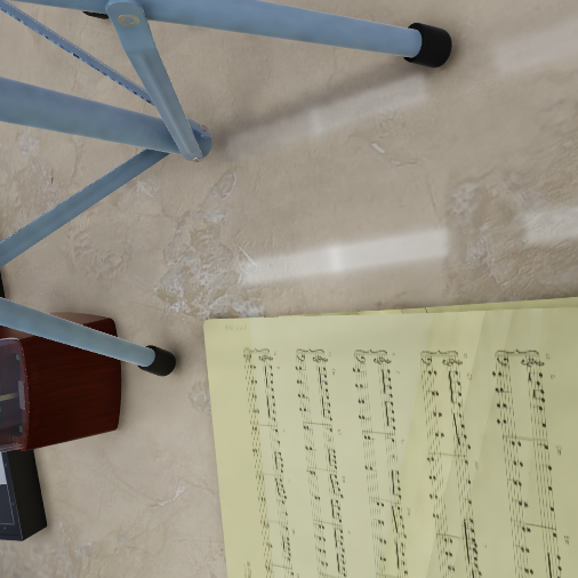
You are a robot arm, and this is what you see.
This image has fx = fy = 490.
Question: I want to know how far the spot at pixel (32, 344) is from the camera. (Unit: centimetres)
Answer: 37.5

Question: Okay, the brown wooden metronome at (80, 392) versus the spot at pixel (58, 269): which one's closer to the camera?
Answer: brown wooden metronome at (80, 392)

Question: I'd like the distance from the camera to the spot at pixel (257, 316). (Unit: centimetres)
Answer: 33.2

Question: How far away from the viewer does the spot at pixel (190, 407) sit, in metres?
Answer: 0.377

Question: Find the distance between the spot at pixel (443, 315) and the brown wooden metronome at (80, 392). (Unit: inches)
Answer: 11.1

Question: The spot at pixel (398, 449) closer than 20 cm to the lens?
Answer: no

